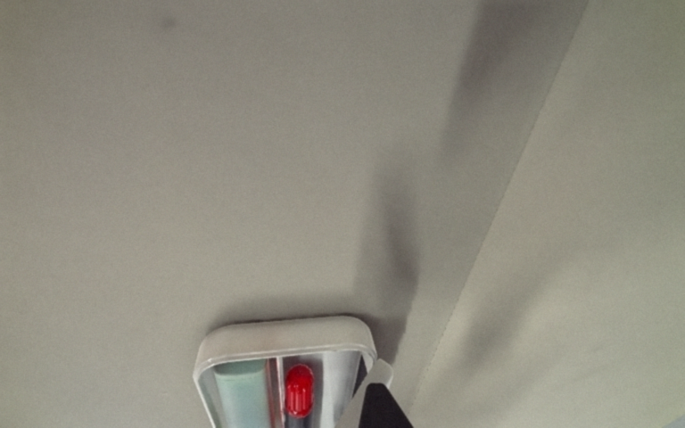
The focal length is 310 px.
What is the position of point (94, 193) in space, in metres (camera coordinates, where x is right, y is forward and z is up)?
(-0.081, 0.103, 0.007)

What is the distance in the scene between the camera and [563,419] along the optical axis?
33.5 centimetres

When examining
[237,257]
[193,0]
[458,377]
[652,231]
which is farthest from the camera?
[458,377]

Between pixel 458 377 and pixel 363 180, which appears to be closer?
pixel 363 180

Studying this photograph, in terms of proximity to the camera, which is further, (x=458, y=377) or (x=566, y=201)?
(x=458, y=377)

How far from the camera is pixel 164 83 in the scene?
0.086 m

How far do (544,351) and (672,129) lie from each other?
169mm

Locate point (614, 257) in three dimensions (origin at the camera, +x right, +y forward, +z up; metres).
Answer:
(0.145, 0.168, -0.023)

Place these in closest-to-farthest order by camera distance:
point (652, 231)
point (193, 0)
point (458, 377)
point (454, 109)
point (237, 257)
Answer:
point (193, 0) → point (454, 109) → point (237, 257) → point (652, 231) → point (458, 377)

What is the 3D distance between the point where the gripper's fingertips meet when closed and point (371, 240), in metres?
0.063

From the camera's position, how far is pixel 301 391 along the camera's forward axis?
0.168m

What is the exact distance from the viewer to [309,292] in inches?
5.84

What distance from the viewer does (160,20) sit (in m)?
0.078

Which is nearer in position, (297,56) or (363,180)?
(297,56)

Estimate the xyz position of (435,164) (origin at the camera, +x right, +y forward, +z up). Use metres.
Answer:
(0.034, 0.116, 0.018)

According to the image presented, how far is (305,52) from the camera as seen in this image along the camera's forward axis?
0.285 ft

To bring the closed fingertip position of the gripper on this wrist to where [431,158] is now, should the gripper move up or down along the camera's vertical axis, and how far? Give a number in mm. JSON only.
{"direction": "up", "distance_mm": 72}

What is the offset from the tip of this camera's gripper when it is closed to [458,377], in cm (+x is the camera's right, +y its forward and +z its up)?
(7.6, 14.5, -6.9)

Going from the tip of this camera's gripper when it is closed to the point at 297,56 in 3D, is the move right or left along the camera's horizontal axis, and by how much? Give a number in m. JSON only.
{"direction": "left", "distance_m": 0.021}

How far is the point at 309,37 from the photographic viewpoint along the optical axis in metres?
0.085

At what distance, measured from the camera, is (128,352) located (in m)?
0.156

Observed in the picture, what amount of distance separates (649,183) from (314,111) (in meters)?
0.151

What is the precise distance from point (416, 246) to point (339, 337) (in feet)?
0.186

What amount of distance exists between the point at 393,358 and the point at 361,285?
0.257 ft

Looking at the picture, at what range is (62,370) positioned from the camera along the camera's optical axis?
157mm

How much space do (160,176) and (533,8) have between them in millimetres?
123

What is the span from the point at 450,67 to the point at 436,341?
159mm
